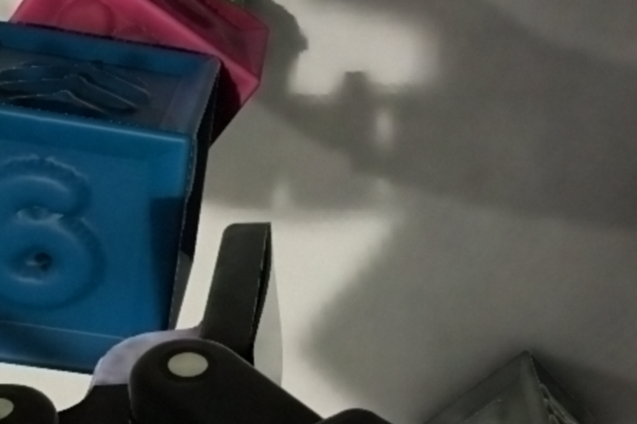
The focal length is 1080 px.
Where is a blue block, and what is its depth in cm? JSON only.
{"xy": [3, 182], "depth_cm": 19.9}
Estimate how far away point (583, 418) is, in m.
0.403
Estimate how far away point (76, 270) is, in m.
0.205
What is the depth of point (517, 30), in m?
0.356
